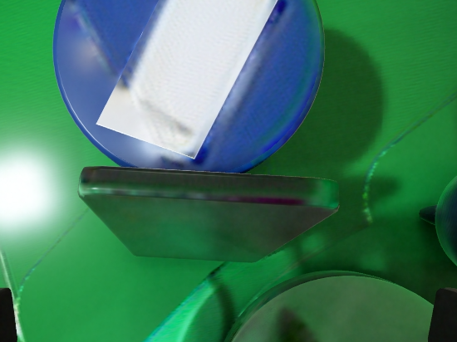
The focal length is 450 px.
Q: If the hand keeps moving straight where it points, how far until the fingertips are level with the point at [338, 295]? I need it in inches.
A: 4.8 inches
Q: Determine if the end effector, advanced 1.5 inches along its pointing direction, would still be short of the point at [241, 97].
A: yep
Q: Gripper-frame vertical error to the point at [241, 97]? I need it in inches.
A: 1.5 inches up
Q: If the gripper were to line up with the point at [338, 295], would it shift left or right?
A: right
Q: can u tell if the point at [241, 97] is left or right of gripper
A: right
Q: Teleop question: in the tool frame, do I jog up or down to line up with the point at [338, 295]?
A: down
